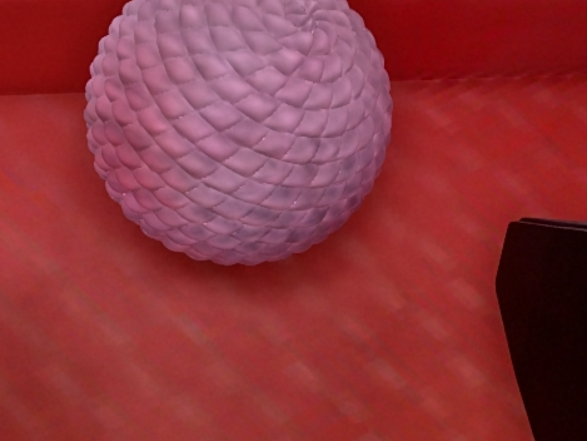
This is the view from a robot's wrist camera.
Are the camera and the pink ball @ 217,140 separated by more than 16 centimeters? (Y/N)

N

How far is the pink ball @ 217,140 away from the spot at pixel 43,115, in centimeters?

5.0

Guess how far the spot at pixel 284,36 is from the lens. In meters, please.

0.107

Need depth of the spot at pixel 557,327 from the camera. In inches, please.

3.7

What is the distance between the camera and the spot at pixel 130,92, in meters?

0.108

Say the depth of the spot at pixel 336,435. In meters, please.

0.129

